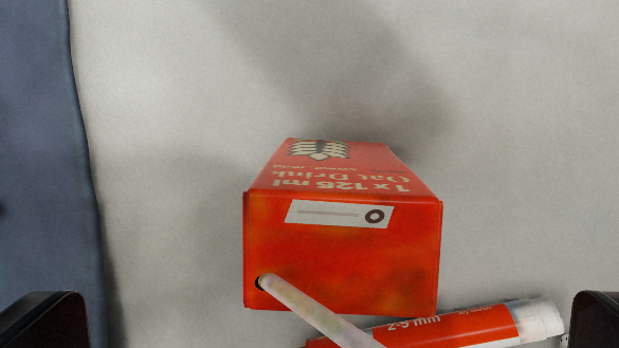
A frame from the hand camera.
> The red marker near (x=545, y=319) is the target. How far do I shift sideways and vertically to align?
9.4 cm right, then 6.9 cm down.
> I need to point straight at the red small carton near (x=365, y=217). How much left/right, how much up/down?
0.8 cm right, then 0.7 cm up.
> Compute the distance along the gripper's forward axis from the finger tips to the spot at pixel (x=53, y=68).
About 11.3 cm.
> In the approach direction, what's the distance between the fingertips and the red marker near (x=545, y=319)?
About 9.5 cm.
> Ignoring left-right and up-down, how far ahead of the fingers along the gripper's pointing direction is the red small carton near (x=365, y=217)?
About 2.7 cm.
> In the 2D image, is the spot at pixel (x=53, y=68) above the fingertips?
Yes.
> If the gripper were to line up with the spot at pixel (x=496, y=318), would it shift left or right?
Right.
